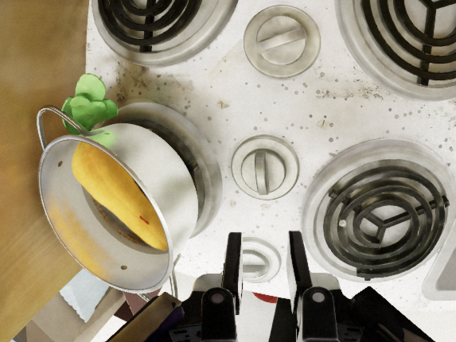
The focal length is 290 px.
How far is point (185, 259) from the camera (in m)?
0.270
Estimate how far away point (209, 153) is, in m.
0.222
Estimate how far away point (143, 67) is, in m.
0.217
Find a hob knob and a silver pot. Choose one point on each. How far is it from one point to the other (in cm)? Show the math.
Hob knob: at (265, 169), depth ≈ 20.1 cm
Silver pot: at (69, 221), depth ≈ 20.7 cm
Offset across the image ≈ 17.7 cm
Depth offset = 20.7 − 20.1 = 0.6 cm
Straight-line distance = √(offset across the image² + depth offset²) = √(17.7² + 0.6²) = 17.7 cm
